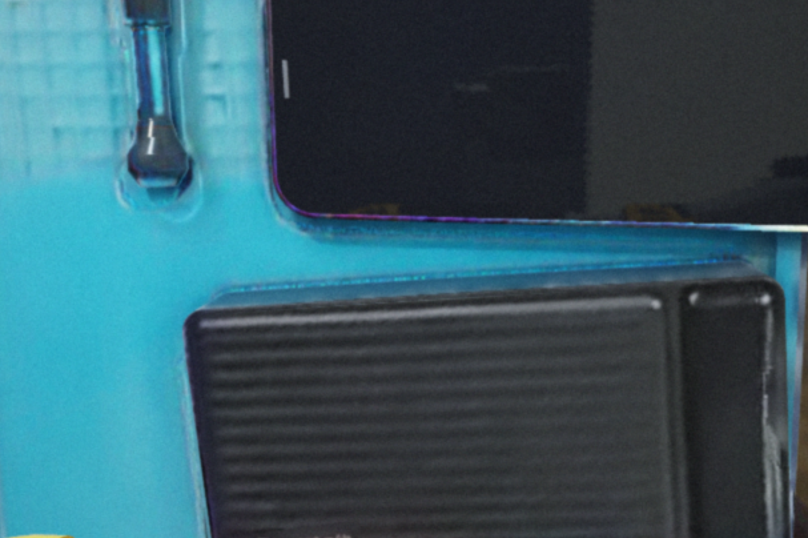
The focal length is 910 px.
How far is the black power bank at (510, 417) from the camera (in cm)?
20.3
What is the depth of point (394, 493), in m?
0.205
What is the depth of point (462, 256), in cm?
22.2
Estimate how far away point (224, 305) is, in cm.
20.6
